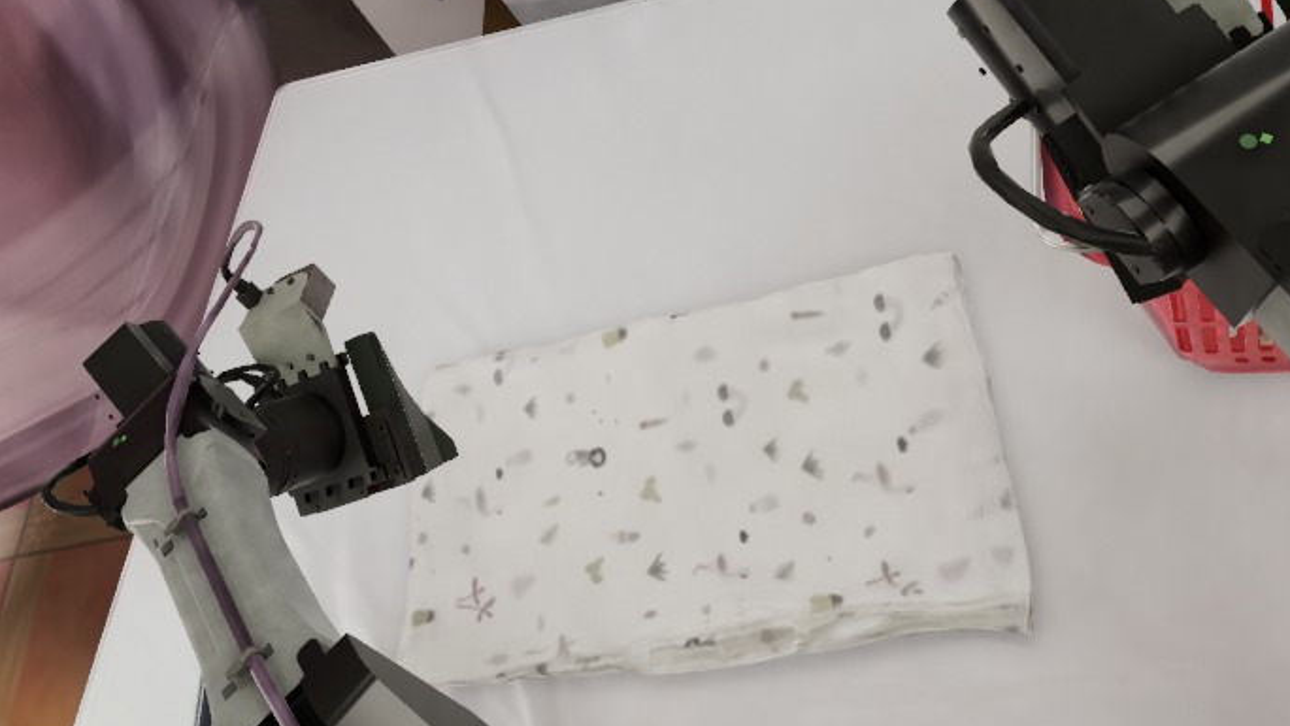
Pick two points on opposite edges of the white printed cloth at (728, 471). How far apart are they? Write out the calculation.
Actual span ≈ 48.3 cm
Opposite edges: (411, 508), (1003, 440)
Span in the image = √((1003 − 411)² + (508 − 440)²) = 596 px
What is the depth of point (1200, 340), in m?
0.781
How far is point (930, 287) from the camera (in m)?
0.940
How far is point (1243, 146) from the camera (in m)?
0.338
